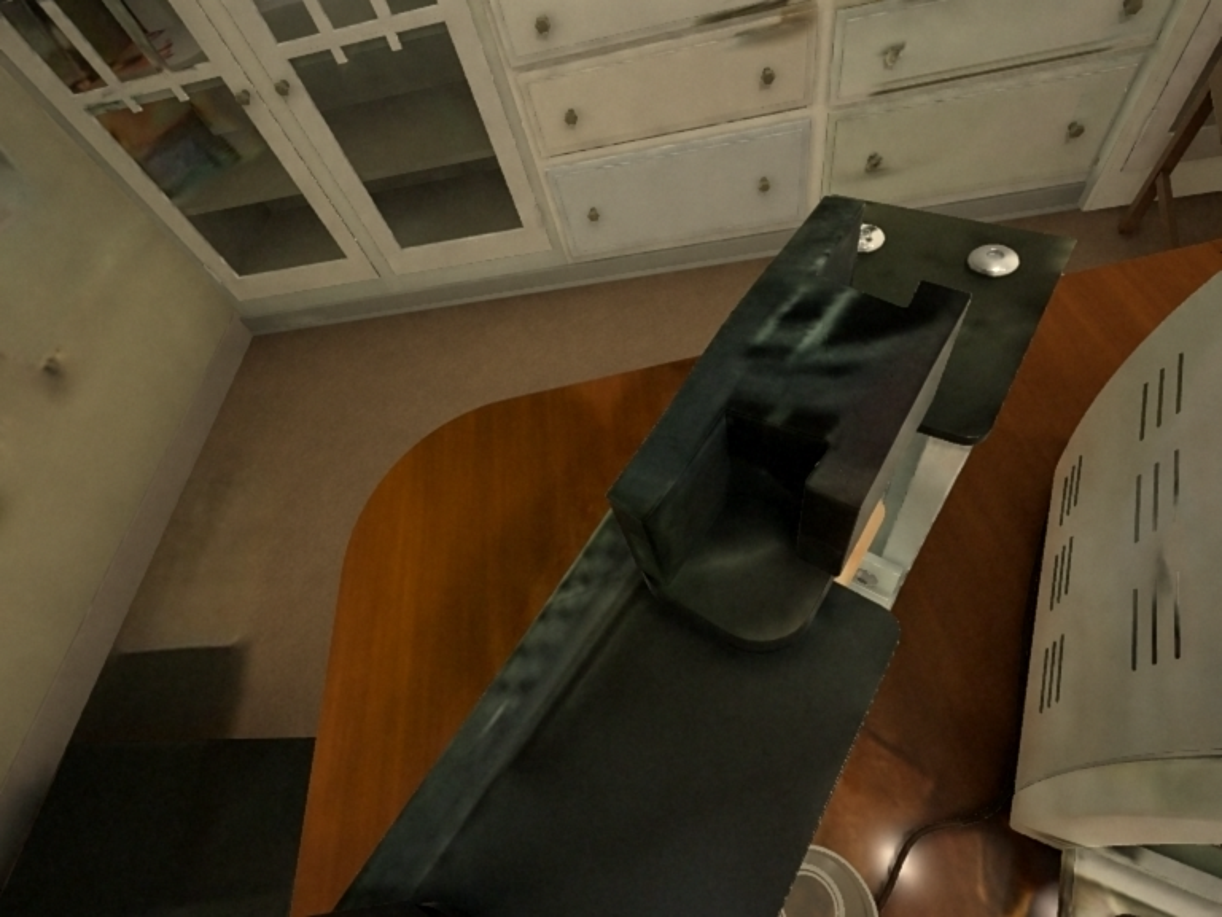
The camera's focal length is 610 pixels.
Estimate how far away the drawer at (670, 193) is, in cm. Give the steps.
Actual size ≈ 63.5 cm
Edges: (560, 215), (807, 168)
Size in the image = sqrt((807 - 560)^2 + (215 - 168)^2) = 251 px
Depth = focal length * actual size / size in the image = 610 * 63.5 / 251 = 154.3 cm
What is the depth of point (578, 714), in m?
0.144
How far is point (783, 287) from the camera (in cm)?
13.9
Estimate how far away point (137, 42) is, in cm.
130.6
